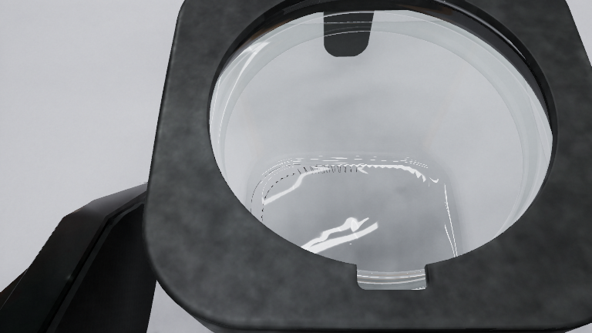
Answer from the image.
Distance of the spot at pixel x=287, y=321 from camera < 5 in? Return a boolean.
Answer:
true
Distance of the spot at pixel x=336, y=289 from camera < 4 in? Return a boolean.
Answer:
true
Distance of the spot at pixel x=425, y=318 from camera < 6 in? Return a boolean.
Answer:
true
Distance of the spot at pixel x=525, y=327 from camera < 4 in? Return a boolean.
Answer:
true
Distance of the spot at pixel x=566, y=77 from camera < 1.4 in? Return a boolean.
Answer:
false
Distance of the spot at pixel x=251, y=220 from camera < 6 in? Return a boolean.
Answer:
true
